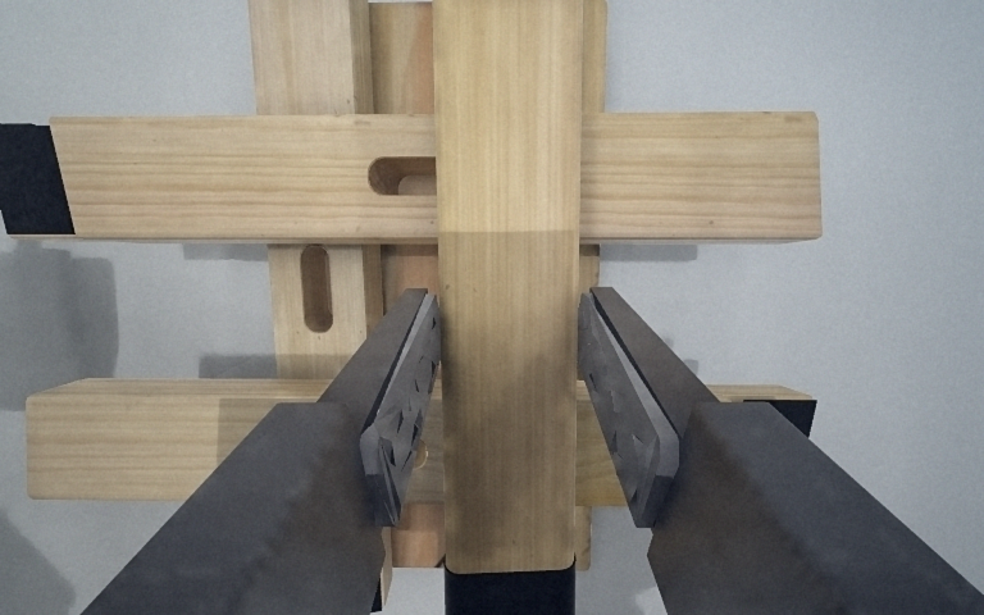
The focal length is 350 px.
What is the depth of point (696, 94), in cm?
15.8
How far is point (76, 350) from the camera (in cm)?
17.7
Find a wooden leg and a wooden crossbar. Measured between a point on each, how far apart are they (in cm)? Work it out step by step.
Wooden leg: at (387, 181), depth ≈ 10.7 cm
Wooden crossbar: at (513, 337), depth ≈ 6.9 cm
Gap across the image ≈ 5.7 cm
Depth gap = 10.7 − 6.9 = 3.8 cm
Total distance = √(gap across the image² + depth gap²) = √(5.7² + 3.8²) = 6.9 cm
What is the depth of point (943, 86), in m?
0.156
